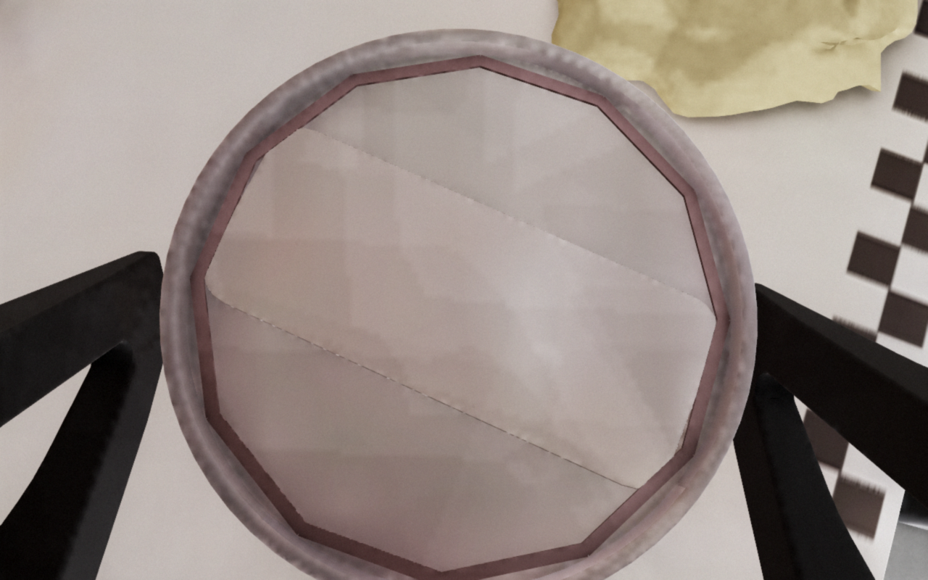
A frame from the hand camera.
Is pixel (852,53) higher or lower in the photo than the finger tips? higher
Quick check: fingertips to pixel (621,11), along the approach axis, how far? 5.1 inches
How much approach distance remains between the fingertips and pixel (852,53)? 4.7 inches
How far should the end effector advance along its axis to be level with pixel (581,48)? 4.8 inches
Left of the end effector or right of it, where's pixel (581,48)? right
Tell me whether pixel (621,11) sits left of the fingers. no
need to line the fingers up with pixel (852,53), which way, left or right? right
